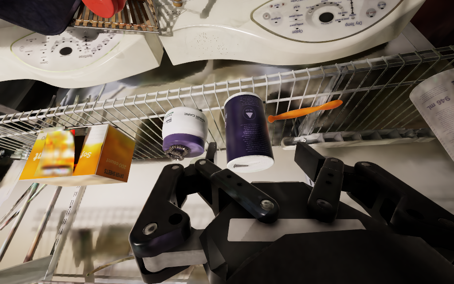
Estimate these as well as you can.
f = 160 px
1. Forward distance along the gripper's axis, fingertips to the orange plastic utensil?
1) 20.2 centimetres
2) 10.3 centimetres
1) 20.2 centimetres
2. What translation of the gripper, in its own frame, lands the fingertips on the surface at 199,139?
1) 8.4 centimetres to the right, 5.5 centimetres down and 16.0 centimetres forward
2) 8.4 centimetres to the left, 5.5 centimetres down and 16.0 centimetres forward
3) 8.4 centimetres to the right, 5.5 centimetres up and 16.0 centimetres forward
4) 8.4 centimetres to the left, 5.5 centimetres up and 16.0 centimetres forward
2) 8.4 centimetres to the left, 5.5 centimetres down and 16.0 centimetres forward
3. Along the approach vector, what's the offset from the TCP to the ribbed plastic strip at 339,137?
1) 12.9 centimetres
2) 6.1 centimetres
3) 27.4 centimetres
3) 27.4 centimetres
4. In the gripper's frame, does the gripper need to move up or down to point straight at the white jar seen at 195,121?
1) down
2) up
1) down
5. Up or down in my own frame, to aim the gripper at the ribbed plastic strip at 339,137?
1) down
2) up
1) down
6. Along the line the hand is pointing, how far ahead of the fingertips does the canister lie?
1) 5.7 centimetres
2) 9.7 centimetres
2) 9.7 centimetres
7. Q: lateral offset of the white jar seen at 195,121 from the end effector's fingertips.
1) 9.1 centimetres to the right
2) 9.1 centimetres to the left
2) 9.1 centimetres to the left
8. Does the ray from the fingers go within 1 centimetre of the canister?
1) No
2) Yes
1) No
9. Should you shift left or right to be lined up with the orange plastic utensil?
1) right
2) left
1) right
